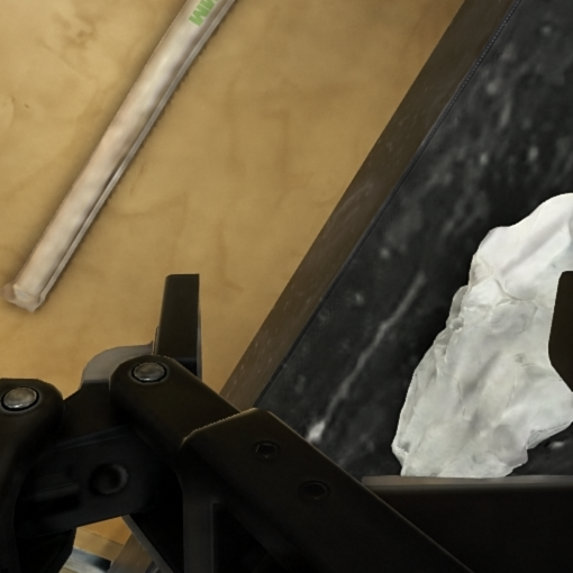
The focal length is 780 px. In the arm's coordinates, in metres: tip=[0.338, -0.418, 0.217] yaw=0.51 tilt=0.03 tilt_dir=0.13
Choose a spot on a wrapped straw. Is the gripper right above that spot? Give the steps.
Wrapped straw: at (81, 203)
Spot straight below the gripper: (271, 96)
Gap right in the picture ≈ -0.094 m
Gap up in the picture ≈ -0.047 m
Picture right, in the arm's axes = (cos(yaw), sin(yaw)) = (cos(0.51), sin(0.51)) = (0.873, 0.488)
Picture up, in the arm's axes = (-sin(yaw), cos(yaw)) = (-0.488, 0.873)
Move = gap right × picture right + gap up × picture up = -0.094 × (0.873, 0.488) + (-0.047) × (-0.488, 0.873) = (-0.059, -0.087) m
Target = tip + move = (0.338, -0.418) + (-0.059, -0.087) = (0.279, -0.505) m
Distance to move = √((-0.059)² + (-0.087)²) = 0.105 m
Lined up (within 0.02 m)? 0.105 ≥ 0.02, so no
